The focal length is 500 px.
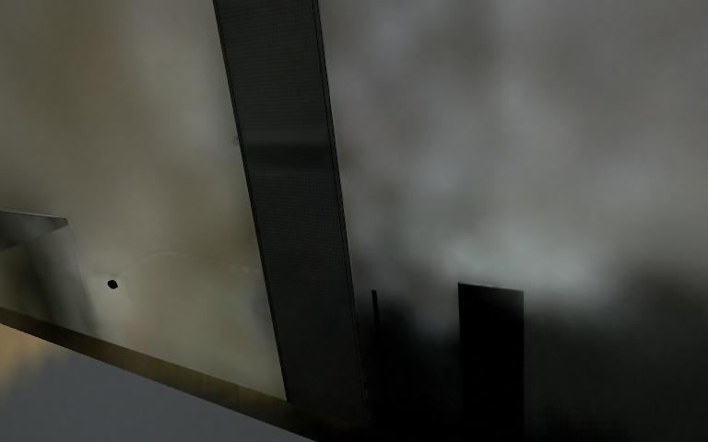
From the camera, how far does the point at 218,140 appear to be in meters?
1.44

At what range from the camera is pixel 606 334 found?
106.2cm

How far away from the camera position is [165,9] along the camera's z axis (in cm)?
137.9

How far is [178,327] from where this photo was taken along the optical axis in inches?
73.95

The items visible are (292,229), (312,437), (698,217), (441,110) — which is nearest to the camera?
(698,217)

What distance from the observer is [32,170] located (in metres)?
2.03

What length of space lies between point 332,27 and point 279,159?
1.230ft

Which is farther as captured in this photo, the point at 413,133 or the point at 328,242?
the point at 328,242

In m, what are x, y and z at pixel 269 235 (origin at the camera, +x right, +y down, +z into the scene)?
(-0.245, 0.042, 1.463)

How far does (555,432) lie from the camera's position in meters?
1.21

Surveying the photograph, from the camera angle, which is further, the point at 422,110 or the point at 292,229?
the point at 292,229

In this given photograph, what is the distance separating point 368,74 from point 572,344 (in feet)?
2.47

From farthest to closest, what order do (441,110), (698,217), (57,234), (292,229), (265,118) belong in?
(57,234), (292,229), (265,118), (441,110), (698,217)

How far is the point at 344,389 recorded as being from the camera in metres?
1.52

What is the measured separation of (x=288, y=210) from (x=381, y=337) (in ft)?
1.43

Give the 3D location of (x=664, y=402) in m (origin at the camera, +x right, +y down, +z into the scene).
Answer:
(0.646, 0.379, 1.048)

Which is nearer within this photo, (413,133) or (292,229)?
(413,133)

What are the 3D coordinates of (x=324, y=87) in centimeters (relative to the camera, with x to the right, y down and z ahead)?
(-7.1, -32.0, 120.1)

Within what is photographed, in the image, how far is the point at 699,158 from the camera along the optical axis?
2.864ft

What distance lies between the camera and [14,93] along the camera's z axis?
6.255 feet

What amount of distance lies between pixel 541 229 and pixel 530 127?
216mm

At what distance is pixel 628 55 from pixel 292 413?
136.4 centimetres

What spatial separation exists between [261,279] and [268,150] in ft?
1.39
